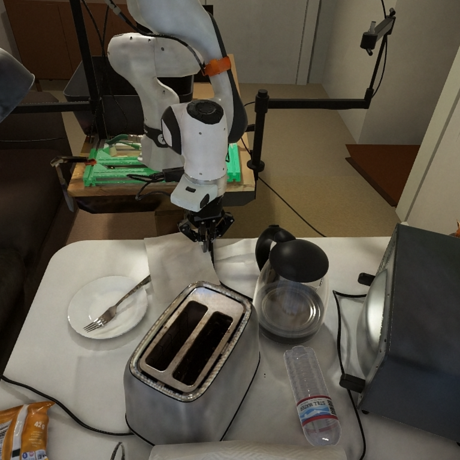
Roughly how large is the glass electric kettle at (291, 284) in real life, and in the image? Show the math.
Real size ≈ 22.5 cm
Edge pixels: (288, 344), (294, 236)
Apparent size = √((294 - 288)² + (344 - 236)²) = 108 px
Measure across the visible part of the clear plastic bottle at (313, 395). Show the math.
Real size ≈ 6.2 cm
Edge pixels: (295, 402), (328, 391)
Apparent size = √((328 - 295)² + (402 - 391)²) = 35 px
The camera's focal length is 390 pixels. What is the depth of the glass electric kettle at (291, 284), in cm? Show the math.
Distance = focal length × real size / apparent size = 390 × 22.5 / 108 = 81.2 cm
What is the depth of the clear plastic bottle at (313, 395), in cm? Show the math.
Distance = focal length × real size / apparent size = 390 × 6.2 / 35 = 69.1 cm
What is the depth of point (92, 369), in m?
0.774
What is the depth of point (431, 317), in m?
0.657
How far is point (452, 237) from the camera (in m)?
0.818
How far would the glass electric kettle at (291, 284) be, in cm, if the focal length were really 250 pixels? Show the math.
Distance = focal length × real size / apparent size = 250 × 22.5 / 108 = 52.1 cm
